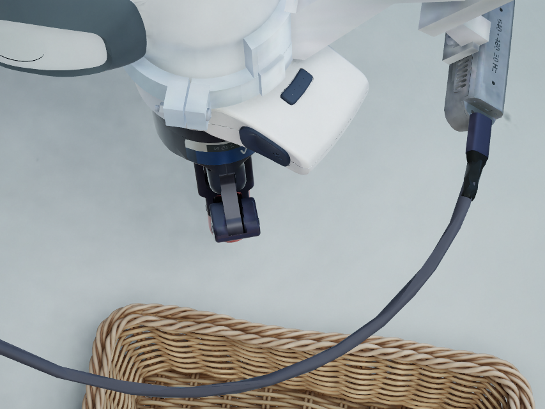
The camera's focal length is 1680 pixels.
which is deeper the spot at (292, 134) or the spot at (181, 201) The spot at (181, 201)
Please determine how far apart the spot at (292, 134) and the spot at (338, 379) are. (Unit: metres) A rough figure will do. 0.3 metres
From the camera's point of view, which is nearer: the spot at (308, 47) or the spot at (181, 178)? The spot at (308, 47)
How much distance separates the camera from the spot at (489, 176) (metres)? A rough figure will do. 1.2 metres
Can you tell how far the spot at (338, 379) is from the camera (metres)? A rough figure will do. 1.2 metres
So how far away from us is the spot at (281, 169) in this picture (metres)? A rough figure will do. 1.3 metres
